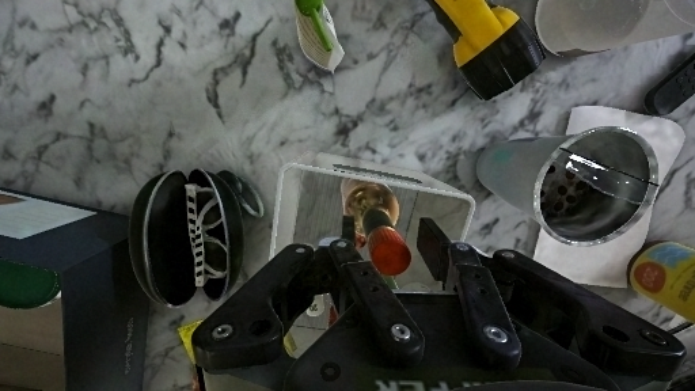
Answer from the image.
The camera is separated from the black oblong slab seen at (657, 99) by 0.299 meters.
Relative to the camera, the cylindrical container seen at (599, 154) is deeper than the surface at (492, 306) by 0.122 meters.
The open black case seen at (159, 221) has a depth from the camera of 0.302 meters.
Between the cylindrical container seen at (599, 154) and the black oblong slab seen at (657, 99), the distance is 0.201 meters.
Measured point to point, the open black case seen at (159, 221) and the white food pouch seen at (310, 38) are 0.257 meters apart.
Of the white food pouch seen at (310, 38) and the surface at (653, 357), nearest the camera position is the surface at (653, 357).
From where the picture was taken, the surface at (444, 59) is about 0.293 meters away.
